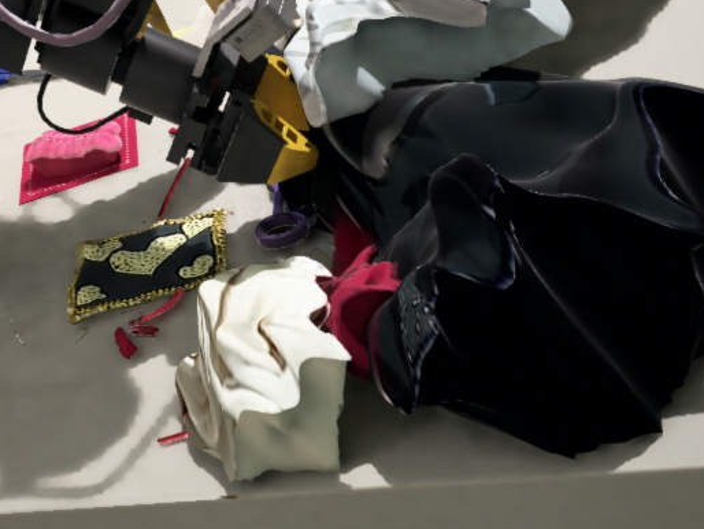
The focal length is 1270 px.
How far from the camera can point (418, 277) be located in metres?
0.708

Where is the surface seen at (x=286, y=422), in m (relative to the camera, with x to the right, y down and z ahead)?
(-0.037, 0.089, 0.711)

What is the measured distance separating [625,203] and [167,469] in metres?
0.313

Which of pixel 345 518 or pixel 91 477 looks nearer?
pixel 345 518

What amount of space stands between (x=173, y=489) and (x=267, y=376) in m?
0.095

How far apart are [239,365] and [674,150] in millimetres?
289

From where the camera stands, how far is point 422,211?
794 millimetres

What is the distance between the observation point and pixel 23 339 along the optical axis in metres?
0.919

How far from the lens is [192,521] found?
750 mm

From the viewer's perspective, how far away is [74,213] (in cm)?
104.5

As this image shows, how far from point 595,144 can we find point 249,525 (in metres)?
0.306

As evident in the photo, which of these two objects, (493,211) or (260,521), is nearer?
(493,211)

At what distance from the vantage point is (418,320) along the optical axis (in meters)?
0.687

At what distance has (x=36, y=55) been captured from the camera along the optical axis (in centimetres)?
133.1

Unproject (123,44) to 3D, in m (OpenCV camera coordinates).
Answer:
(-0.156, -0.150, 0.867)

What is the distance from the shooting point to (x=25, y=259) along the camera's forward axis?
100.7 cm

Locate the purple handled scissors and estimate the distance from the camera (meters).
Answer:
[270, 221], 0.935 meters

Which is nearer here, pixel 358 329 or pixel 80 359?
pixel 358 329
